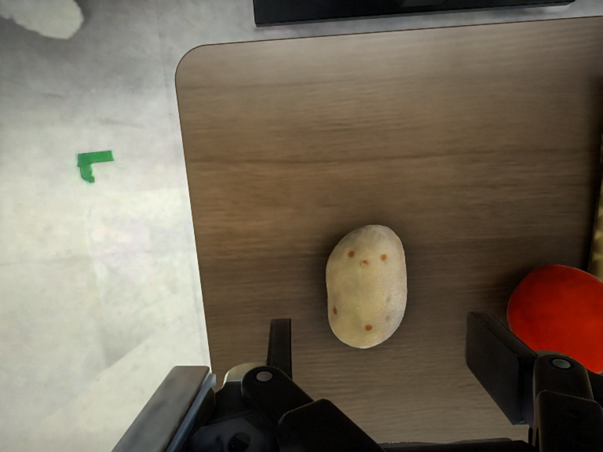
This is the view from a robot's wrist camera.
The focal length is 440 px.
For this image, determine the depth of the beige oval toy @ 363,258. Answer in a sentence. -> Relative to the camera, the beige oval toy @ 363,258 sits at a depth of 196 millimeters.
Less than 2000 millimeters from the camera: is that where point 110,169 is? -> Yep
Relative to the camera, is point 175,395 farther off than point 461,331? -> Nope
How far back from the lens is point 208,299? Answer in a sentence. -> From the lens, point 208,299 is about 232 millimeters away.
